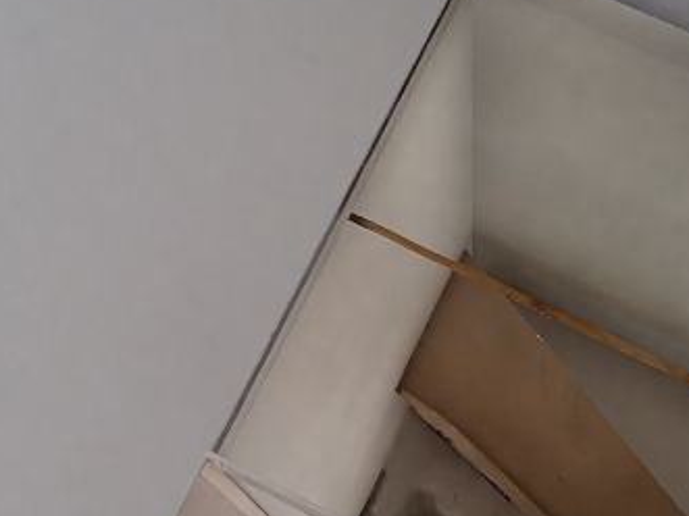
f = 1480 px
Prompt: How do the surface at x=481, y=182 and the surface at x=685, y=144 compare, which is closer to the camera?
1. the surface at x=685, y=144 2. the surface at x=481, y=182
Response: 1

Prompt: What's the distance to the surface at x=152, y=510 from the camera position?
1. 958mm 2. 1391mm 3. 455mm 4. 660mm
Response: 4

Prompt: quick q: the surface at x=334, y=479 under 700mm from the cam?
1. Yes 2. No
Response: 2

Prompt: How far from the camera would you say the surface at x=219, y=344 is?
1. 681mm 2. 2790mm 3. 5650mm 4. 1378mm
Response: 1

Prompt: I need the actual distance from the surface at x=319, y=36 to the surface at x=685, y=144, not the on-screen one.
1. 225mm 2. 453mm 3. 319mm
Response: 1

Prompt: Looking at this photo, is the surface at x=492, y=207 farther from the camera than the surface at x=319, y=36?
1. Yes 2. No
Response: 1

